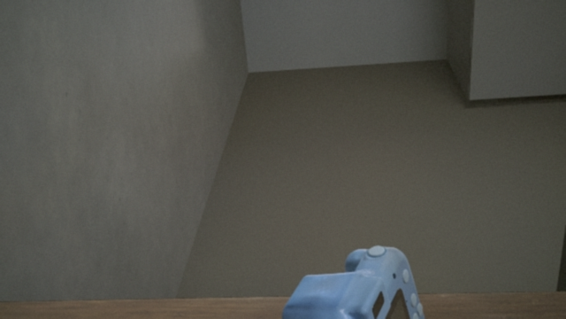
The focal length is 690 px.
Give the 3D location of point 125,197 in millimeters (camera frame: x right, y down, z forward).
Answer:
(-318, 76, 1380)

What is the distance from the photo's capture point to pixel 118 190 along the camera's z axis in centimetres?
134.6

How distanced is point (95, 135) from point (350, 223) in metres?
0.918

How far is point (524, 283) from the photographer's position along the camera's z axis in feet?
5.459

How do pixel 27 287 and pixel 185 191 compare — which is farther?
pixel 185 191

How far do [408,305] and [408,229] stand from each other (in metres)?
1.623

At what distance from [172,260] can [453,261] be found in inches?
28.15

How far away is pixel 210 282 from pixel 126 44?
0.667m

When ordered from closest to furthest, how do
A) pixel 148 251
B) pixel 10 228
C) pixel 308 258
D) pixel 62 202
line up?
pixel 10 228, pixel 62 202, pixel 148 251, pixel 308 258

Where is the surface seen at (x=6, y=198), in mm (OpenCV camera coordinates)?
(-369, 53, 916)

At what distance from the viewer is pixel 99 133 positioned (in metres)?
1.254

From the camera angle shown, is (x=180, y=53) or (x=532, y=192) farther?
(x=532, y=192)

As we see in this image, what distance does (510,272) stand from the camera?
170.5 cm

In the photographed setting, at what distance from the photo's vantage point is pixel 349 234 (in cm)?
190.3

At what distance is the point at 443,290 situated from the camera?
166.8 cm

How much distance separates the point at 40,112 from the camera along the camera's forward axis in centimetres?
102.2

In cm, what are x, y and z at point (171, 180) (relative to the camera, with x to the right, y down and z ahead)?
(-28.1, 5.2, 172.3)

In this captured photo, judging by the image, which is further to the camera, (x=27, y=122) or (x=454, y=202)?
(x=454, y=202)

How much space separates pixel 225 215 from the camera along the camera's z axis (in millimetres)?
2037

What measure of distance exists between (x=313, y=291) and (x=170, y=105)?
1.494 metres

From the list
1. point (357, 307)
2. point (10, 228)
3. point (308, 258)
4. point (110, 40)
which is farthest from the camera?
point (308, 258)

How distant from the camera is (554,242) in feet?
5.894

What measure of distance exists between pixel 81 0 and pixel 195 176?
0.863 meters
